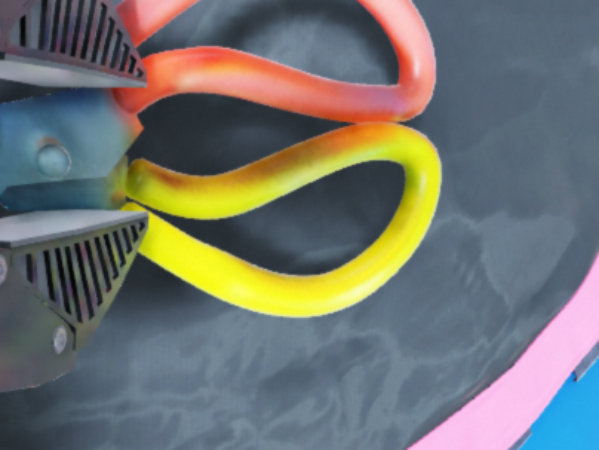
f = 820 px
Q1. how far is the surface at (306,444) from the surface at (350,418) in real life
[A] 0.050 m
[B] 0.024 m
A1. B

Q2. Report the depth value at the surface at (146,349).
[A] 0.046 m
[B] 0.086 m
[C] 0.300 m
[D] 0.160 m
A2. C

Q3. Quick one: depth of the surface at (350,418)?
[A] 0.354 m
[B] 1.313 m
[C] 0.682 m
[D] 2.527 m
A3. A

Q4. Which sits further from the lens, the surface at (2,43) or the surface at (559,376)?
[A] the surface at (559,376)
[B] the surface at (2,43)
A4. A

Q5. Work out whether the surface at (586,122) or the surface at (306,444) is the more distant one.
[A] the surface at (306,444)
[B] the surface at (586,122)
A5. B

Q6. What's the camera depth reading for the surface at (521,82)?
[A] 0.387 m
[B] 0.272 m
A6. A

Q7. How far is the surface at (586,122) from the surface at (2,43)?
[A] 0.595 m
[B] 0.337 m
A7. B

